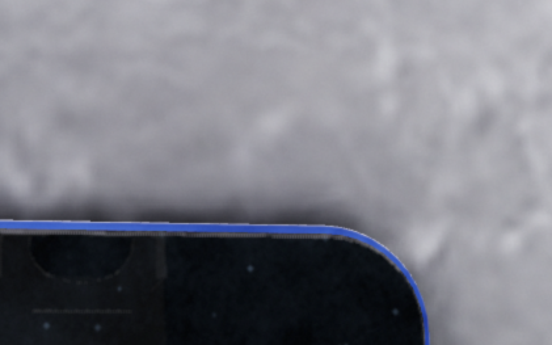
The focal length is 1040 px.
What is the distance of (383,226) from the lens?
12.3cm

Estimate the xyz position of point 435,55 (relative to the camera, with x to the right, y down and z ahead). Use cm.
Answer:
(1.9, -1.4, 12.6)

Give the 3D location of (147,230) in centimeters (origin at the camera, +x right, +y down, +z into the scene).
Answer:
(-1.4, 0.6, 11.1)

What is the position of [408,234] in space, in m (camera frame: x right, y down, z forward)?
(0.015, 0.007, 0.123)

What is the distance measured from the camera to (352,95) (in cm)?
12.4

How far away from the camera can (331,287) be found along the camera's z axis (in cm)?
11.3

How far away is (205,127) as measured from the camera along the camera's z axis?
0.396 ft

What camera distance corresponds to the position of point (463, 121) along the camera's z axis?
125mm

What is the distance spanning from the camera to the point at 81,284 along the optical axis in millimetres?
109

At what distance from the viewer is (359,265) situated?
0.114m

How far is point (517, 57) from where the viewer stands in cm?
12.7

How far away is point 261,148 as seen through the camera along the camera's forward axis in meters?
0.121
